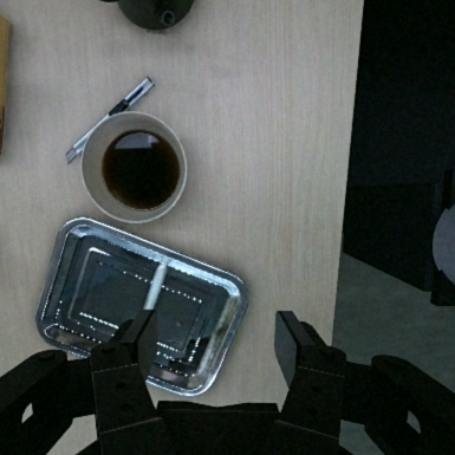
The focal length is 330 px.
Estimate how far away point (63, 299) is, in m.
0.46
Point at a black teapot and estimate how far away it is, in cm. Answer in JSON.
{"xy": [163, 0], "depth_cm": 34.0}
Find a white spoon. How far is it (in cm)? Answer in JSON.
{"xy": [161, 268], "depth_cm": 43.6}
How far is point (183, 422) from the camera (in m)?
0.08
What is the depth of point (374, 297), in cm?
115.0
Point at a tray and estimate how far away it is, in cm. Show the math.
Location: (93, 299)
Endpoints: (46, 271), (231, 343)
Span in pixels = √((231 - 46)² + (343 - 271)²) = 199 px
Real span ≈ 26.4 cm
Depth = focal length · real span / span in pixels = 330 · 26.4 / 199 = 43.8 cm
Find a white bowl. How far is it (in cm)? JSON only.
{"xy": [124, 187], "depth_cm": 40.2}
